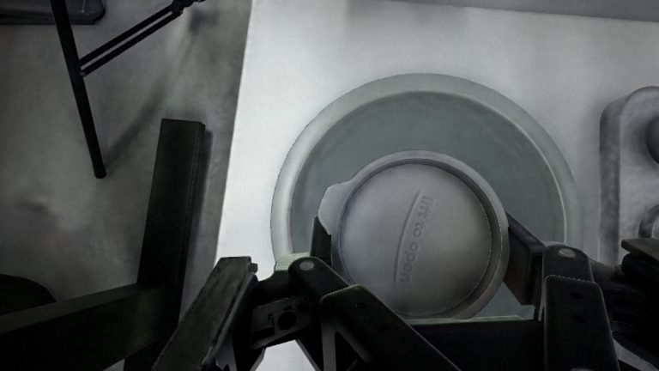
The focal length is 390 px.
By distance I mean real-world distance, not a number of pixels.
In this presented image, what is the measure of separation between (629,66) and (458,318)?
0.612 ft

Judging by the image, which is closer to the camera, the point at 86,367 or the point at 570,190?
the point at 570,190

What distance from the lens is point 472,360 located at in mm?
83

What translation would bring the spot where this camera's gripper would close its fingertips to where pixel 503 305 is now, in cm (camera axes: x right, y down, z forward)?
(6.8, 5.1, 5.5)

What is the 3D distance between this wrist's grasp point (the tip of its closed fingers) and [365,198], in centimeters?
2.9

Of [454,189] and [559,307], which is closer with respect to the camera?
[559,307]

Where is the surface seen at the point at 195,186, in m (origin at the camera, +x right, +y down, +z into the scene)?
(-0.222, 0.002, 0.652)

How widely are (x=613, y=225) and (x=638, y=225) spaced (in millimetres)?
10

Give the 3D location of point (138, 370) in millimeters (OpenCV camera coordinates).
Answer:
(-294, 285, 607)

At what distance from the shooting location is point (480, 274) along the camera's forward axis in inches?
5.81

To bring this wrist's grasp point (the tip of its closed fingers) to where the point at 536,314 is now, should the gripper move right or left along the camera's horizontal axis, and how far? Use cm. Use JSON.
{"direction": "right", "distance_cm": 3.5}

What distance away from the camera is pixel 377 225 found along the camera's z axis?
0.495 feet

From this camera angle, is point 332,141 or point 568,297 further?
point 332,141

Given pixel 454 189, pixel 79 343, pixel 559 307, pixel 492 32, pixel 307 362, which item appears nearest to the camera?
pixel 559 307

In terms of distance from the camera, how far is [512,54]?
22.4 cm

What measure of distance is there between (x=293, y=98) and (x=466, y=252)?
0.424 feet

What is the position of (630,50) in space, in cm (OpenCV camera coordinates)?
(17.0, -7.6, 22.3)

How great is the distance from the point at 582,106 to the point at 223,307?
0.722ft

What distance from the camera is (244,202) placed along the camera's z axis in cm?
21.8

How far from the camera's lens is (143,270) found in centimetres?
62.6

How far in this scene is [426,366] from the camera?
7.5 centimetres

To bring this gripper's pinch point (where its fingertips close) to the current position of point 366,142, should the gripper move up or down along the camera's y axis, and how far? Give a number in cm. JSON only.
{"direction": "up", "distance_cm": 4.6}

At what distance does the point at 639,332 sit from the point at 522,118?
0.130 m

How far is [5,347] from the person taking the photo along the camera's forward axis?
316 millimetres

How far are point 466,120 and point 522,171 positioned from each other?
0.044 m

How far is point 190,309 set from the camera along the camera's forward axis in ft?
0.311

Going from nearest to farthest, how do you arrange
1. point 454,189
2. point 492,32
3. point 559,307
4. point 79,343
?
point 559,307 < point 454,189 < point 492,32 < point 79,343
